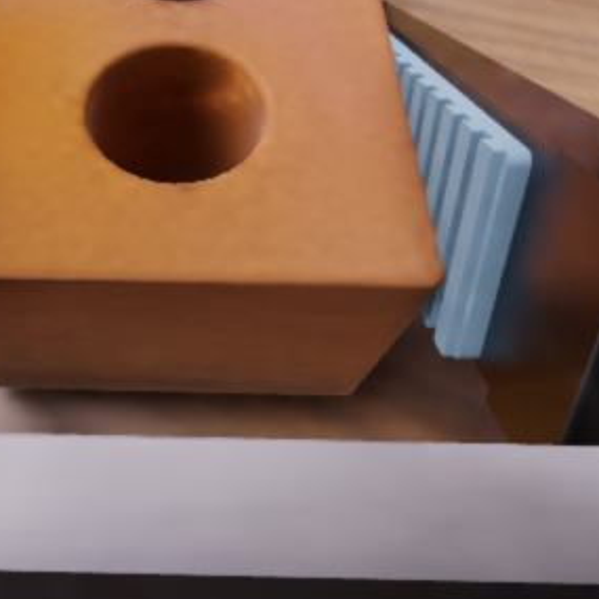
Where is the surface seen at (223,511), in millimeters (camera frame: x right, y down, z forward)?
(-3, 7, 24)

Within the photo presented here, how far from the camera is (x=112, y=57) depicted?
7.1cm

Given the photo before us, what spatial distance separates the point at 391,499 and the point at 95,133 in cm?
6.3

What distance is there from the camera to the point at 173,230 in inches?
2.50

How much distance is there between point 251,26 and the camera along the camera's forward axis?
7.7 cm

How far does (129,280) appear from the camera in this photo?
0.202 ft

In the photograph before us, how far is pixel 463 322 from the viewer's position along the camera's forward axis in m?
0.066

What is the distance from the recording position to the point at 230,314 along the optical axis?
7.0 cm

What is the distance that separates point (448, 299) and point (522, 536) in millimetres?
43

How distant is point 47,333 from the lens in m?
0.073

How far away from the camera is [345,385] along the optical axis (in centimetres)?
9.6

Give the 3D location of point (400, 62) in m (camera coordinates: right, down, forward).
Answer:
(0.012, -0.028, 0.076)

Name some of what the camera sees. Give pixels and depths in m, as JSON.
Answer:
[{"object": "brown block", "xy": [225, 131], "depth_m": 0.087}]
